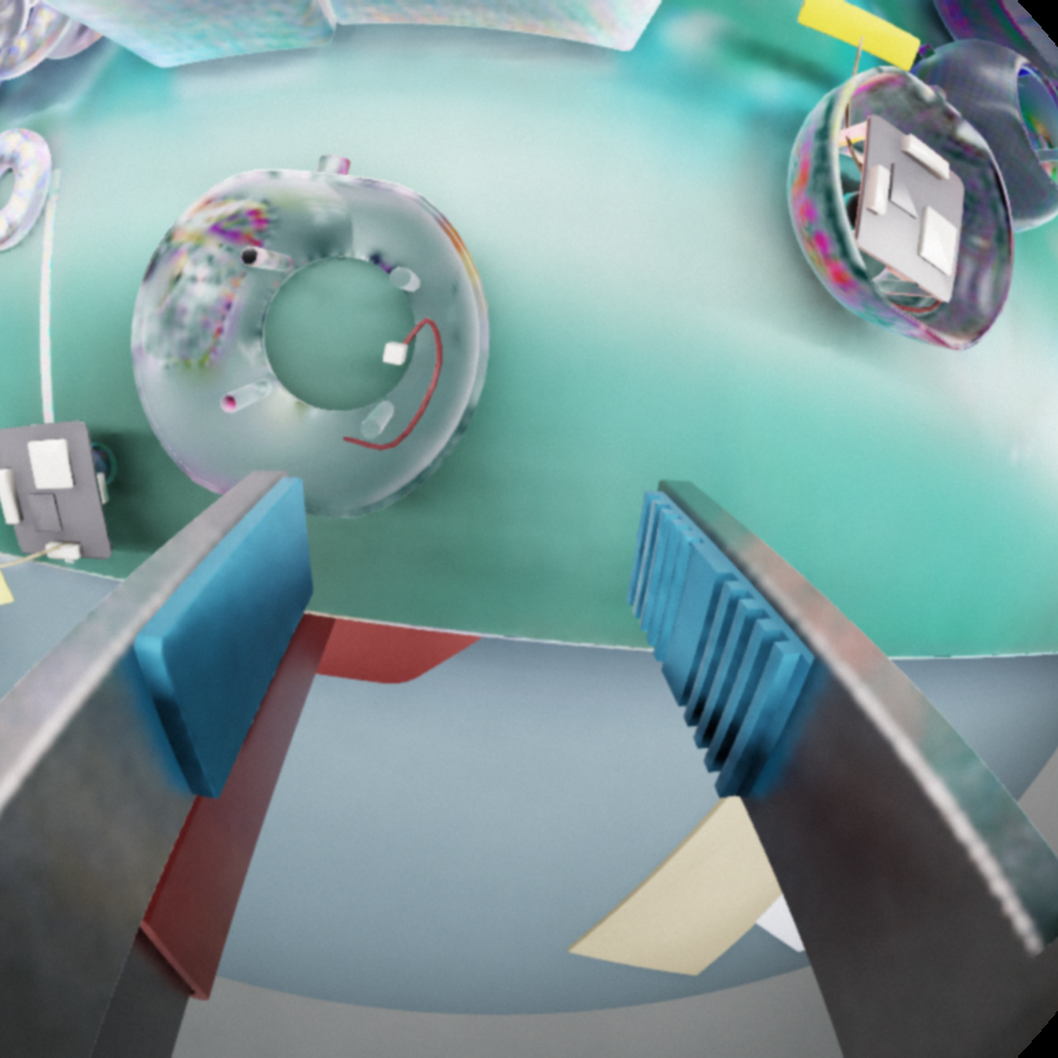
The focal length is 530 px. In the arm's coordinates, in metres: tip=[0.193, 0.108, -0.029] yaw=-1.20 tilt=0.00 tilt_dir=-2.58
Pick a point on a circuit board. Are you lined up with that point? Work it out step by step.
Circuit board: at (35, 496)
Going straight down, the gripper lands at: (469, 451)
Gap right in the picture ~ -0.118 m
Gap up in the picture ~ -0.002 m
Picture right, in the arm's axes = (cos(yaw), sin(yaw)) = (cos(-1.20), sin(-1.20)) = (0.362, -0.932)
Picture up, in the arm's axes = (-sin(yaw), cos(yaw)) = (0.932, 0.362)
Move = gap right * picture right + gap up * picture up = -0.118 * (0.362, -0.932) + (-0.002) * (0.932, 0.362) = (-0.045, 0.109) m
Goal = tip + move = (0.193, 0.108) + (-0.045, 0.109) = (0.148, 0.217) m
Distance to move = sqrt((-0.045)**2 + 0.109**2) = 0.118 m
Lined up (within 0.02 m)? 0.118 >= 0.02, so no
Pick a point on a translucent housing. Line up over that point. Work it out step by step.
Translucent housing: at (262, 227)
Going straight down, the gripper lands at: (469, 451)
Gap right in the picture ~ -0.048 m
Gap up in the picture ~ 0.057 m
Picture right, in the arm's axes = (cos(yaw), sin(yaw)) = (cos(-1.20), sin(-1.20)) = (0.362, -0.932)
Picture up, in the arm's axes = (-sin(yaw), cos(yaw)) = (0.932, 0.362)
Move = gap right * picture right + gap up * picture up = -0.048 * (0.362, -0.932) + 0.057 * (0.932, 0.362) = (0.036, 0.065) m
Goal = tip + move = (0.193, 0.108) + (0.036, 0.065) = (0.229, 0.173) m
Distance to move = sqrt(0.036**2 + 0.065**2) = 0.074 m
Already lined up (within 0.02 m)? 0.074 >= 0.02, so no
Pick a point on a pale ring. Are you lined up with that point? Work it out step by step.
Pale ring: at (2, 229)
Going straight down, the gripper lands at: (469, 451)
Gap right in the picture ~ -0.145 m
Gap up in the picture ~ 0.078 m
Picture right, in the arm's axes = (cos(yaw), sin(yaw)) = (cos(-1.20), sin(-1.20)) = (0.362, -0.932)
Picture up, in the arm's axes = (-sin(yaw), cos(yaw)) = (0.932, 0.362)
Move = gap right * picture right + gap up * picture up = -0.145 * (0.362, -0.932) + 0.078 * (0.932, 0.362) = (0.020, 0.163) m
Goal = tip + move = (0.193, 0.108) + (0.020, 0.163) = (0.213, 0.271) m
Distance to move = sqrt(0.020**2 + 0.163**2) = 0.164 m
Lined up (within 0.02 m)? 0.164 >= 0.02, so no
